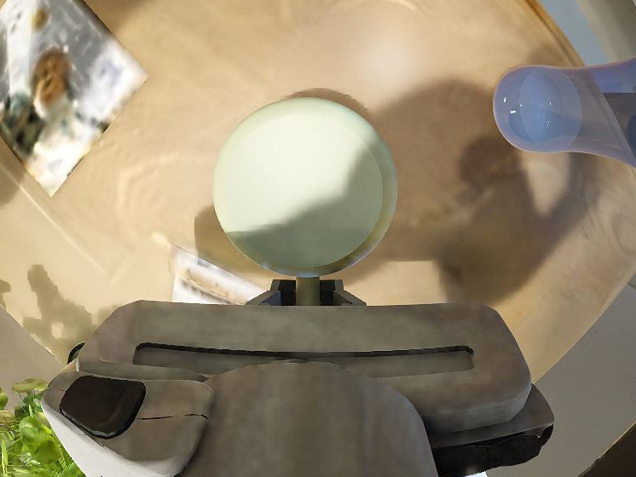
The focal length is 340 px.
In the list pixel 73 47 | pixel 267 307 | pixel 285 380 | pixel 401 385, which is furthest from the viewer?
pixel 73 47

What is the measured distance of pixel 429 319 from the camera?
151mm

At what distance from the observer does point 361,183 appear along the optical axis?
170mm

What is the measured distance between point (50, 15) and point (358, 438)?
38.0 centimetres

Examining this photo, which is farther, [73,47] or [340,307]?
[73,47]

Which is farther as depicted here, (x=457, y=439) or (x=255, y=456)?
(x=457, y=439)

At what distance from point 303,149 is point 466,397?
131 millimetres

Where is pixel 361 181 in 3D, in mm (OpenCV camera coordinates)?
(22, -29, 169)

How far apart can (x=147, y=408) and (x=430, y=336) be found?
0.373 feet

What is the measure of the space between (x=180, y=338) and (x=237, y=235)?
0.066 m

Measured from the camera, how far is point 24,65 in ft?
0.684

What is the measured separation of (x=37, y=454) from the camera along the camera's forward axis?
141 mm

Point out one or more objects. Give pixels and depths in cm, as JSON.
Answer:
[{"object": "pale green mug", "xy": [301, 221], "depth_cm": 17.8}, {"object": "long thin white tube", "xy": [226, 281], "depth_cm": 28.1}, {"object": "blue water bottle", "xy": [560, 111], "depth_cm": 16.1}]

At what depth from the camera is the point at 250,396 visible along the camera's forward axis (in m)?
0.077

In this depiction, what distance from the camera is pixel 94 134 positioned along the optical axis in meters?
0.237

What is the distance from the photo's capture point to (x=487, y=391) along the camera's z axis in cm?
10.4

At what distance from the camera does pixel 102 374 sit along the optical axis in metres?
0.098

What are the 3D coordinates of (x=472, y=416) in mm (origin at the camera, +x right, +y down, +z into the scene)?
(55, 63, 101)
